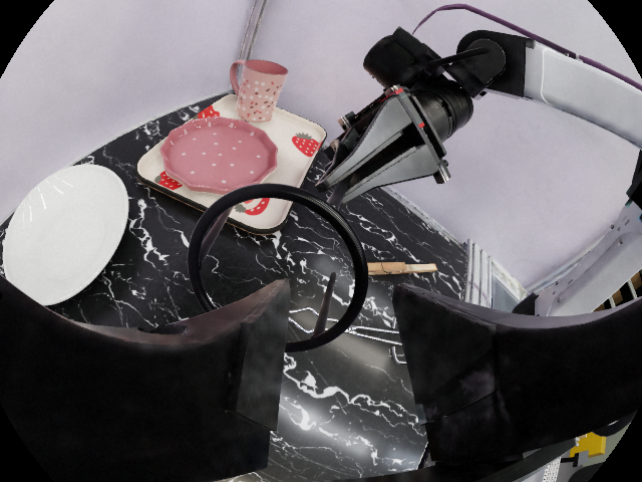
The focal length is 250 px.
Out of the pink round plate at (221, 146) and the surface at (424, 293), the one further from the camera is the pink round plate at (221, 146).
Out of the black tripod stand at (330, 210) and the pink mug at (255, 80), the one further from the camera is the pink mug.
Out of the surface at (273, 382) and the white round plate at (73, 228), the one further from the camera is the white round plate at (73, 228).
